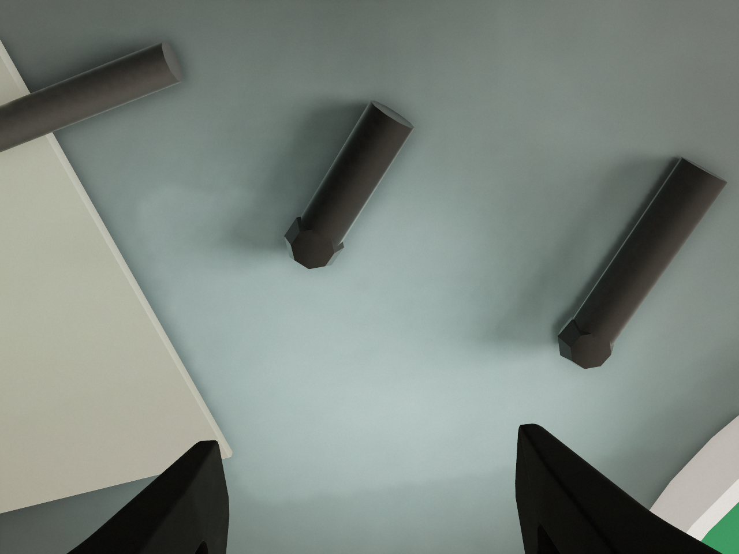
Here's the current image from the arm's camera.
camera depth of the dark bolt seen at <357, 154> = 229 mm
gripper translation to the dark grey rod seen at <63, 108> = 89 mm left, 19 mm up and 136 mm forward
the point at <708, 451> lateral offset from jaws = 131 mm right
horizontal and vertical gripper correction for the dark bolt seen at <357, 154> = 1 mm left and 5 mm up
the point at <84, 395> L/R of the jaws = Left
